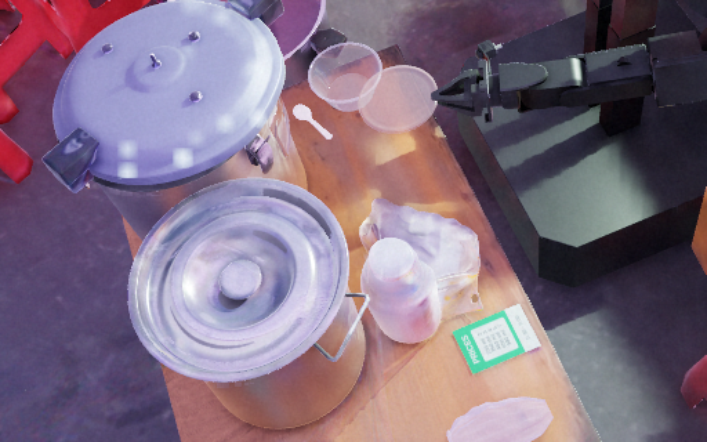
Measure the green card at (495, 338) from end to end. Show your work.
Real size ≈ 11.9 cm
Edge pixels: (462, 353), (530, 324)
Size in pixels = √((530 - 462)² + (353 - 324)²) = 74 px
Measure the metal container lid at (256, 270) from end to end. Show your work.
Real size ≈ 31.7 cm
Edge pixels: (135, 331), (341, 228)
Size in pixels = √((341 - 135)² + (331 - 228)²) = 230 px
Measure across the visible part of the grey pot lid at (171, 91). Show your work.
Real size ≈ 35.0 cm
Edge pixels: (54, 104), (284, 79)
Size in pixels = √((284 - 54)² + (104 - 79)²) = 231 px
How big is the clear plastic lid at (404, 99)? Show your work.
Real size ≈ 13.3 cm
Edge pixels: (357, 99), (432, 99)
Size in pixels = 432 - 357 = 75 px
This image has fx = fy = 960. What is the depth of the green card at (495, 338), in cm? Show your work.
Depth = focal length · real size / size in pixels = 960 · 11.9 / 74 = 154.4 cm
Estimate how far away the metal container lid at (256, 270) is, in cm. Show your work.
Depth = focal length · real size / size in pixels = 960 · 31.7 / 230 = 132.3 cm
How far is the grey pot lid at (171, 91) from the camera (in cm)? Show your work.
Depth = focal length · real size / size in pixels = 960 · 35.0 / 231 = 145.5 cm
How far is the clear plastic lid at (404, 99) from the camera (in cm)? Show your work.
Depth = focal length · real size / size in pixels = 960 · 13.3 / 75 = 170.2 cm
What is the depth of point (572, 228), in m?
2.165
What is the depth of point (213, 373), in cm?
126.7
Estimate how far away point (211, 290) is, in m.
1.368
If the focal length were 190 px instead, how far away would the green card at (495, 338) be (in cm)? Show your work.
Depth = focal length · real size / size in pixels = 190 · 11.9 / 74 = 30.6 cm
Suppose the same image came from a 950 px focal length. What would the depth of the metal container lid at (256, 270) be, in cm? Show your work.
Depth = focal length · real size / size in pixels = 950 · 31.7 / 230 = 130.9 cm
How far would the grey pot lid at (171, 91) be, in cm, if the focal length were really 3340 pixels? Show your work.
Depth = focal length · real size / size in pixels = 3340 · 35.0 / 231 = 506.1 cm
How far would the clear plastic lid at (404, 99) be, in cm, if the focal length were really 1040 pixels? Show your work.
Depth = focal length · real size / size in pixels = 1040 · 13.3 / 75 = 184.4 cm
